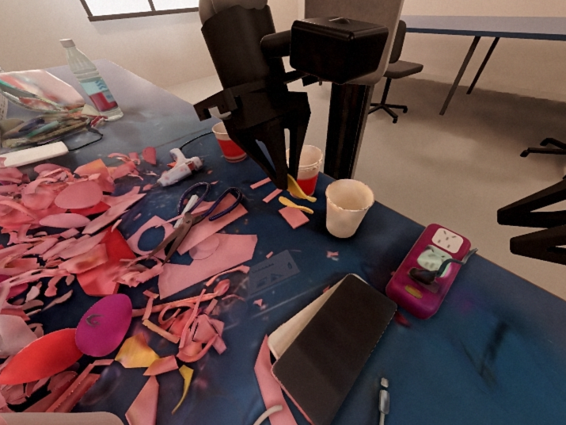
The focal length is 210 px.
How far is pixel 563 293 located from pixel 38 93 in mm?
2400

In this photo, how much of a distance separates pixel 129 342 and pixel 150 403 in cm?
7.9

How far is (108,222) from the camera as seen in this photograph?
38.3cm

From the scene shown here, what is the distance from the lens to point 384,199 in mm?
1468

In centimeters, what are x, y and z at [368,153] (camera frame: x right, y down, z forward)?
(77.7, -53.2, 189.0)

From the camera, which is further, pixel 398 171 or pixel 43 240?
pixel 398 171

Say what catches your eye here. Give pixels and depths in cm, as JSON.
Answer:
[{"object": "black smartphone", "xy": [358, 328], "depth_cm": 23.9}]

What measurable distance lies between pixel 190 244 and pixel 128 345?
15.2cm

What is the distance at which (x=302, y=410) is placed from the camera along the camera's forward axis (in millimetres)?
195

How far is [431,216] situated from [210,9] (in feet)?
5.126

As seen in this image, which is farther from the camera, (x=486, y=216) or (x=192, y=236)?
(x=486, y=216)

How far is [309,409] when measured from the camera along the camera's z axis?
0.639ft

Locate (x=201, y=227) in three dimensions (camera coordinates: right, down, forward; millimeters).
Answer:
(-150, 27, 391)

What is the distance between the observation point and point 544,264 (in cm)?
106.2

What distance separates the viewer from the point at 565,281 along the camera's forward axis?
997 mm

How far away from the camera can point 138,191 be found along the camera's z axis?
1.573 ft

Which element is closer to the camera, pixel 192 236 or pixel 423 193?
pixel 192 236

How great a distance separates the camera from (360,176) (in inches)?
65.53
